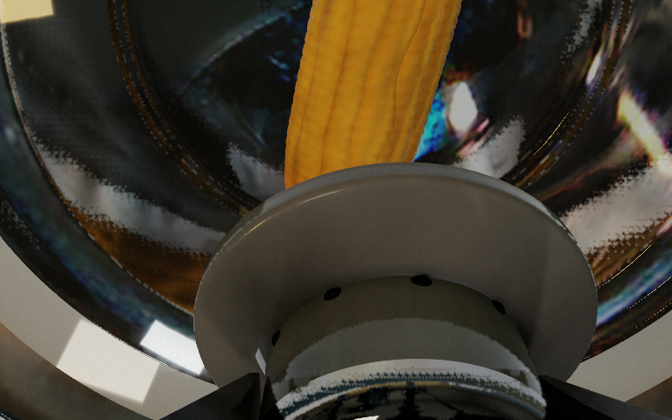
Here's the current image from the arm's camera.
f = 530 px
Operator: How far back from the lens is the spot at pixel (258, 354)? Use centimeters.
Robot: 8.8
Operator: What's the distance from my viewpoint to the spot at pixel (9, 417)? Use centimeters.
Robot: 14.5
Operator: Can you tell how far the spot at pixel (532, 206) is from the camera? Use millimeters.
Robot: 76
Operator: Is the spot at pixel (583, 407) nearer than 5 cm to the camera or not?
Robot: No.
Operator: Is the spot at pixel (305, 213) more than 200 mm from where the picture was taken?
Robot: No.
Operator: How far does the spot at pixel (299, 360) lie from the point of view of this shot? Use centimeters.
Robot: 7.1
